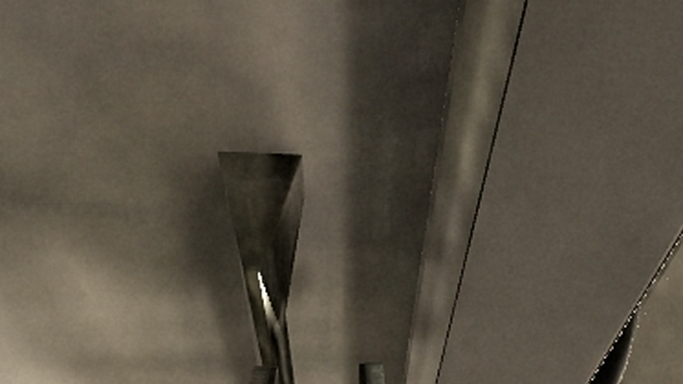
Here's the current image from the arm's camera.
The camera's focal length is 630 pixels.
Give an estimate of the distance between the point at column 341, row 370 and the point at column 191, row 50. Give it in centimeters. approx. 14 centimeters
Find out if the point at column 352, row 187 is farther than 26 centimeters from the camera
Reply YES or NO. NO
Give the depth of the point at column 341, row 370 relative to the camera. Give it in centimeters. approx. 23 centimeters
Estimate the distance between the camera and the point at column 33, row 350. Give it in centimeters. approx. 23 centimeters
Would you say the point at column 390, row 138 lies more than 10 centimeters from where the camera is? Reply YES or NO. YES
Please tell me the depth of the point at column 191, row 50 as seen from the camera. Give it in centimeters. approx. 13 centimeters
Compute the norm of the vector from the point at column 387, row 214 to the point at column 390, row 138. Give it in centimeters. approx. 3 centimeters
Find the distance between the point at column 387, row 214 and the camera. Give it in centimeters. approx. 16 centimeters
